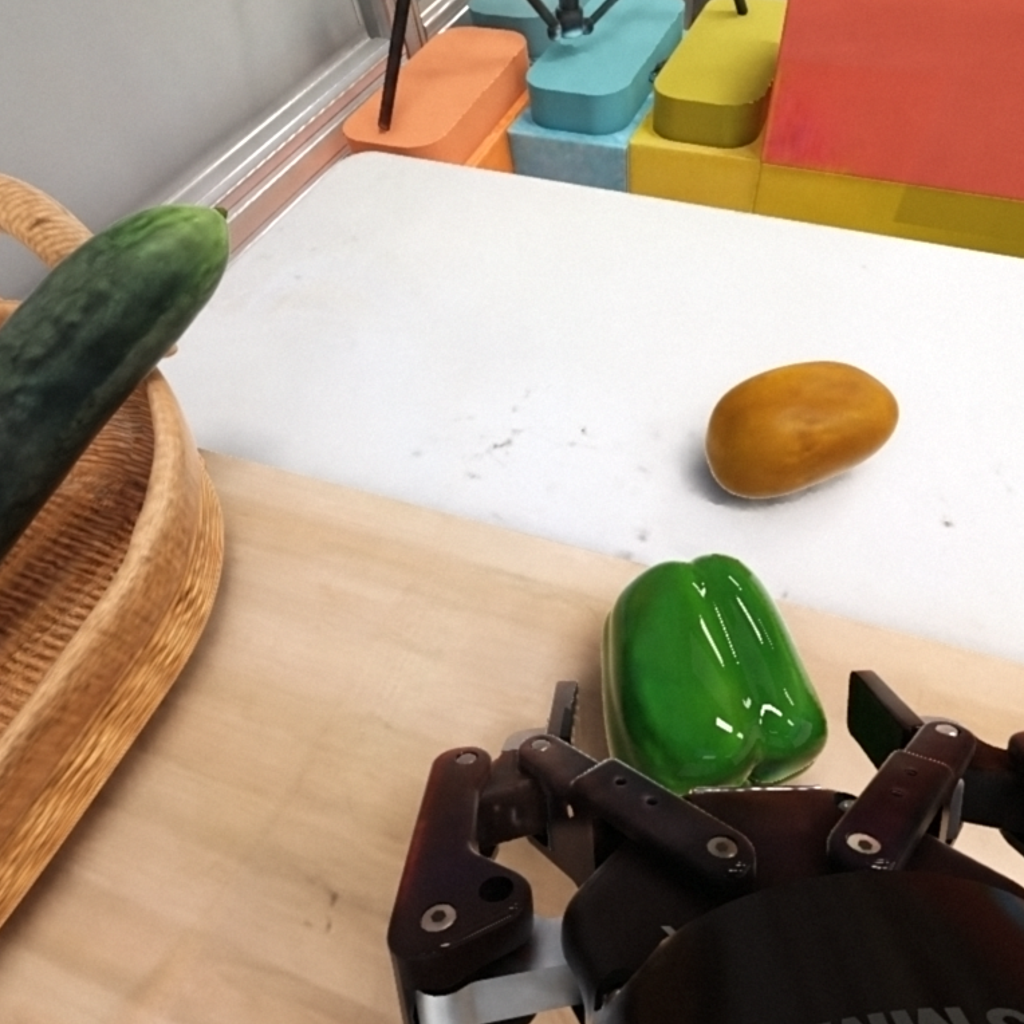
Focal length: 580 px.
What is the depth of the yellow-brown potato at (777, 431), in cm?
27.4
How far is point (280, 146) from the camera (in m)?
0.60
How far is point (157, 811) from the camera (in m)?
0.23
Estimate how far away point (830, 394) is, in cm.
27.5
